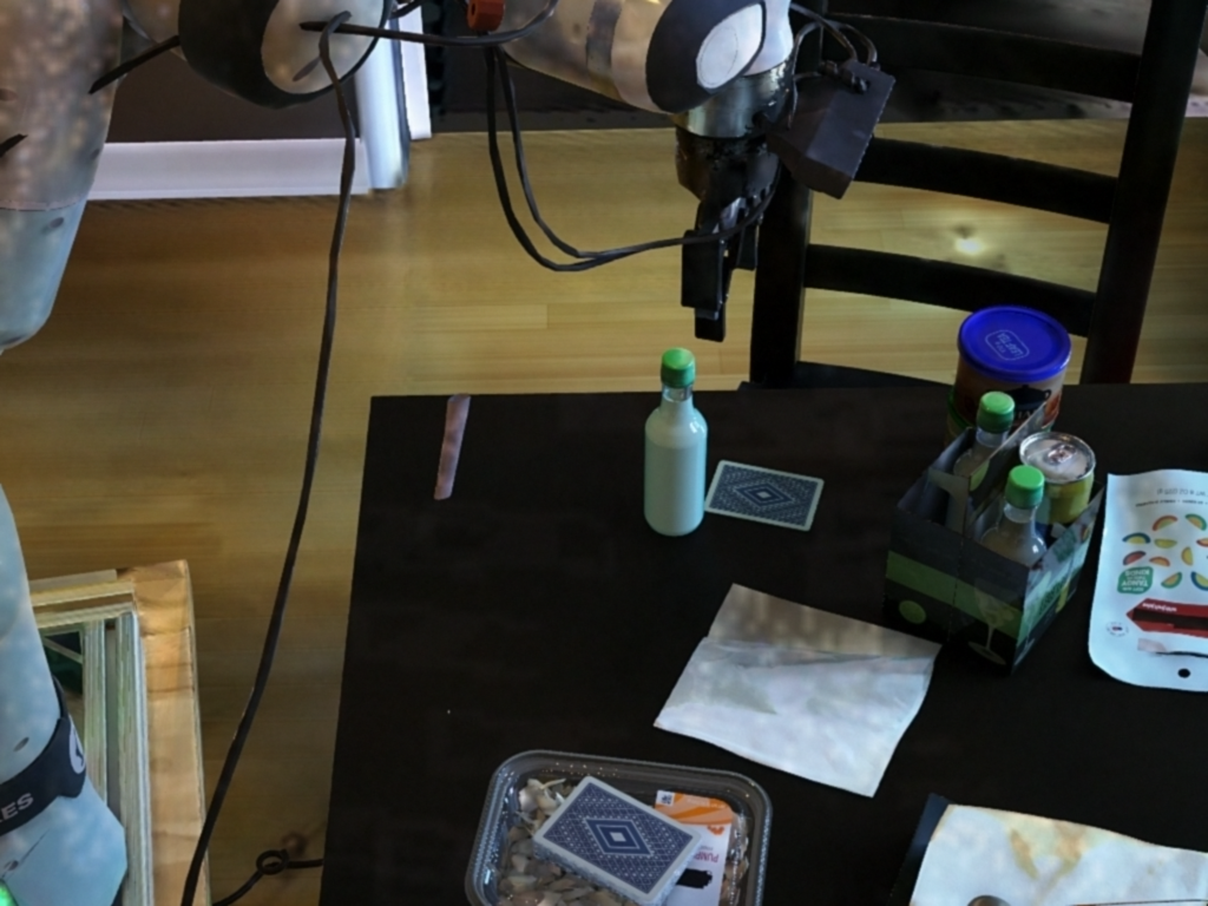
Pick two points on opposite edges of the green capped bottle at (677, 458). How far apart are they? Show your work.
True span ≈ 4.7 cm
Opposite edges: (644, 457), (705, 459)
Span in the image = sqrt((705 - 644)^2 + (459 - 457)^2) = 61 px
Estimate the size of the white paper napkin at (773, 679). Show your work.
True span ≈ 16.7 cm
Opposite edges: (693, 653), (909, 723)
Span in the image = sqrt((909 - 693)^2 + (723 - 653)^2) = 227 px
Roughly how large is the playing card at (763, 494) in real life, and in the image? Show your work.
True span ≈ 8.8 cm
Opposite edges: (711, 485), (817, 505)
Span in the image = sqrt((817 - 711)^2 + (505 - 485)^2) = 108 px
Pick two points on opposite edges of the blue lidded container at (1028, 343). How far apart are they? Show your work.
True span ≈ 8.9 cm
Opposite edges: (957, 343), (1070, 343)
Span in the image = 1070 - 957 = 113 px
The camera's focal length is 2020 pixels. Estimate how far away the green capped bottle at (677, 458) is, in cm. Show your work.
Depth = focal length * true span / span in the image = 2020 * 4.7 / 61 = 155.6 cm
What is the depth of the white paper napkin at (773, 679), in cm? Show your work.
Depth = focal length * true span / span in the image = 2020 * 16.7 / 227 = 148.6 cm
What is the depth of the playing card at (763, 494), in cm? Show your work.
Depth = focal length * true span / span in the image = 2020 * 8.8 / 108 = 164.6 cm
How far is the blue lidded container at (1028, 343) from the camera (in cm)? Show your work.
Depth = focal length * true span / span in the image = 2020 * 8.9 / 113 = 159.1 cm
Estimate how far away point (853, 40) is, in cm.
202.0
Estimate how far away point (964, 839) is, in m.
1.27
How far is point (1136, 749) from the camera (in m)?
1.44
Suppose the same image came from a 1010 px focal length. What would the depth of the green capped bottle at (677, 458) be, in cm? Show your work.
Depth = focal length * true span / span in the image = 1010 * 4.7 / 61 = 77.8 cm
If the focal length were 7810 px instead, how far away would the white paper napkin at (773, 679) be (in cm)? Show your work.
Depth = focal length * true span / span in the image = 7810 * 16.7 / 227 = 574.6 cm
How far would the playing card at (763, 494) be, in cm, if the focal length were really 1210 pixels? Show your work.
Depth = focal length * true span / span in the image = 1210 * 8.8 / 108 = 98.6 cm
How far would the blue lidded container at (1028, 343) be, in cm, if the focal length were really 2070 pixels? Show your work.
Depth = focal length * true span / span in the image = 2070 * 8.9 / 113 = 163.0 cm
